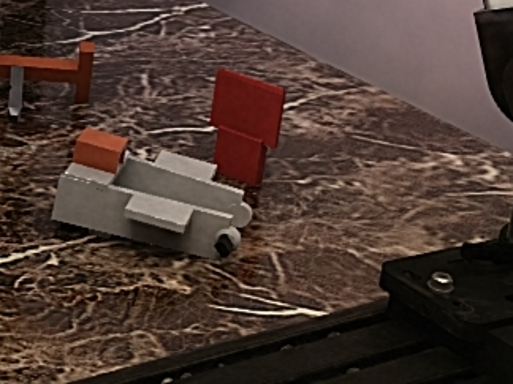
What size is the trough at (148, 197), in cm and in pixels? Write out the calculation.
Physical span: about 10.6 cm
Edge pixels: (62, 172), (243, 226)
Span in the image = sqrt((243 - 62)^2 + (226 - 172)^2) = 189 px
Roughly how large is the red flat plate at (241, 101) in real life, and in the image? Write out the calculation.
Physical span: about 6.2 cm
Edge pixels: (235, 179), (252, 77)
Span in the image = sqrt((252 - 235)^2 + (179 - 77)^2) = 103 px
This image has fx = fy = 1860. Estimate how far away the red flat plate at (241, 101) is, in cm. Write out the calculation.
Depth = focal length * physical span / span in the image = 1860 * 6.2 / 103 = 112.0 cm
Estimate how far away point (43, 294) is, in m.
0.912
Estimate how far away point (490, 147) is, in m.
1.167
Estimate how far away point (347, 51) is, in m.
1.364
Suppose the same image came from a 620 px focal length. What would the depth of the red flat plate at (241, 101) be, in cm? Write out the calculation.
Depth = focal length * physical span / span in the image = 620 * 6.2 / 103 = 37.3 cm
